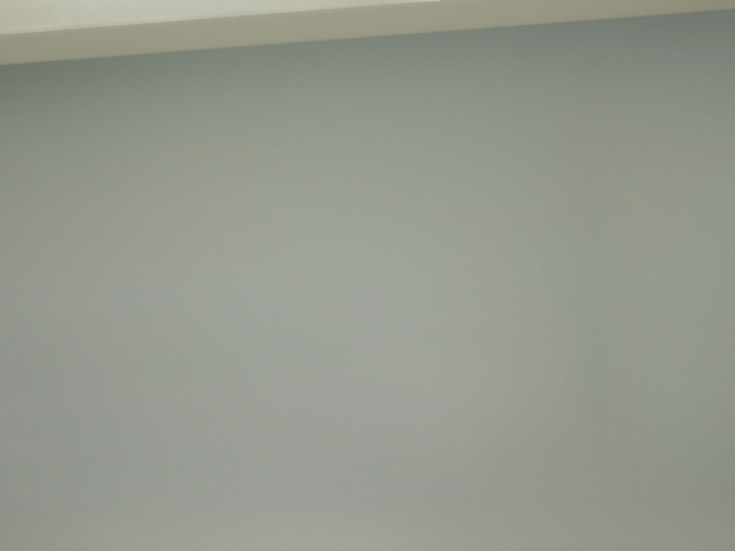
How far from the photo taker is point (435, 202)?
387 mm

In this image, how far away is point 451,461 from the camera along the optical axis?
47.2 centimetres

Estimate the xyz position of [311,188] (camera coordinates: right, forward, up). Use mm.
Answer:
(-15, 386, 23)

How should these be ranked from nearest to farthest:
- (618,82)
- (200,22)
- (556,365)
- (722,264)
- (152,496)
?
(200,22) < (618,82) < (722,264) < (556,365) < (152,496)

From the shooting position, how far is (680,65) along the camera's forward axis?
13.65 inches

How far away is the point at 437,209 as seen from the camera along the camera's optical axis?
0.389 metres

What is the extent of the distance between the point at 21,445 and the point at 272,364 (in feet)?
0.327

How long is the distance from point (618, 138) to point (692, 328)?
3.01 inches

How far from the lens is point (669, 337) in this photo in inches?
16.52

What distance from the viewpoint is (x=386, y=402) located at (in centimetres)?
45.2

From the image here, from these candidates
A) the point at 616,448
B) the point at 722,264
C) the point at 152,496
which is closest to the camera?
the point at 722,264

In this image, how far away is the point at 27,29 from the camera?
0.329m

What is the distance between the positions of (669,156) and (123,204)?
5.70 inches

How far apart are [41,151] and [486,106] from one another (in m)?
0.117

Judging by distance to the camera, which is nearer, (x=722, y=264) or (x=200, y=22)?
(x=200, y=22)

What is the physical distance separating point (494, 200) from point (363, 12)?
84 mm

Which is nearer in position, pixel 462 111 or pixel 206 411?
pixel 462 111

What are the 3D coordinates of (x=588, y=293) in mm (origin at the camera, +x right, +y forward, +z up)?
(61, 408, -5)

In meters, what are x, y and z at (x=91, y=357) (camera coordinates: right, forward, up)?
(-0.084, 0.447, -0.025)

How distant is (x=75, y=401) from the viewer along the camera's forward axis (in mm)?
463

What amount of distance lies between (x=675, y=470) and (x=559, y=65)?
0.170 m

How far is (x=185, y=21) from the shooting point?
323 millimetres

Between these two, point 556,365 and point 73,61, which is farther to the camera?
point 556,365
